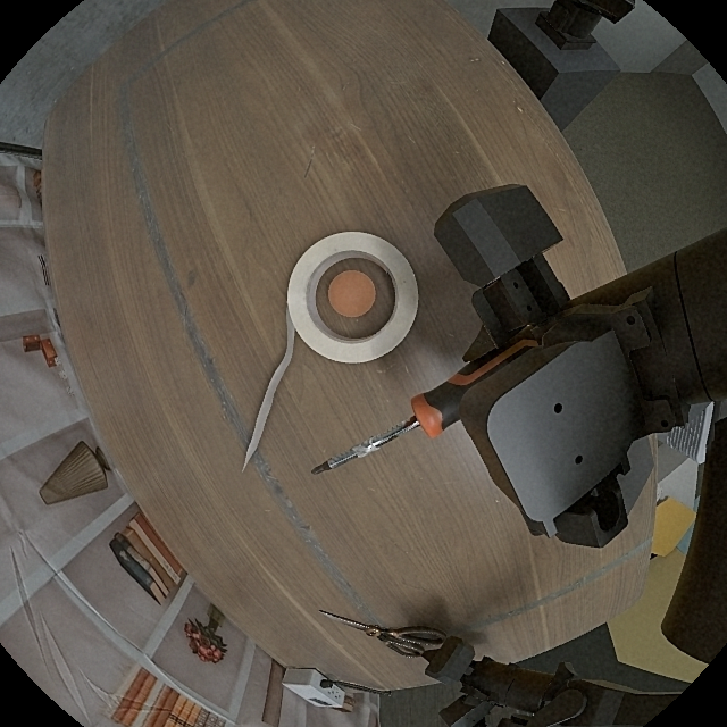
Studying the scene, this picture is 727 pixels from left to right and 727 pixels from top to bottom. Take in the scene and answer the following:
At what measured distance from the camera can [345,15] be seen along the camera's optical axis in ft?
0.748

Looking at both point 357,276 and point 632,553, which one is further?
point 632,553

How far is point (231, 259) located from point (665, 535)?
2.094 m

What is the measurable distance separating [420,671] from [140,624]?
497 mm

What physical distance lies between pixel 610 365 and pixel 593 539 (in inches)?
2.27

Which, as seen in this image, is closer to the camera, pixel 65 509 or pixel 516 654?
pixel 65 509

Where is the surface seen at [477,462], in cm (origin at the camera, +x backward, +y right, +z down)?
(-30.7, 12.0, 10.5)

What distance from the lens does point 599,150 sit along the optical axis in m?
0.913

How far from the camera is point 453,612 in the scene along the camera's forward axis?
13.80 inches

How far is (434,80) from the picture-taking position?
0.241 metres

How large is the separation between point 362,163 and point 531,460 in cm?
29.8

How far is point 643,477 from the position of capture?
119 millimetres

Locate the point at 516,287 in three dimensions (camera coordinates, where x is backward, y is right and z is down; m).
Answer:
(-0.129, 0.069, -0.034)

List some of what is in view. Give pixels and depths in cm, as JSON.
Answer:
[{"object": "orange ball", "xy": [345, 295], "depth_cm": 25.2}, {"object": "white power strip box", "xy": [303, 686], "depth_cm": 37.2}, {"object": "masking tape", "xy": [352, 349], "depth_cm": 27.6}, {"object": "scissors", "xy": [387, 641], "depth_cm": 35.9}]

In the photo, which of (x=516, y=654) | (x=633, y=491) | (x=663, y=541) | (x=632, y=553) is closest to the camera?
(x=633, y=491)

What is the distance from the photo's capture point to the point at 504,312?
137 millimetres

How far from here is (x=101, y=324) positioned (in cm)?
33.0

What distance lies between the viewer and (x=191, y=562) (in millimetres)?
385
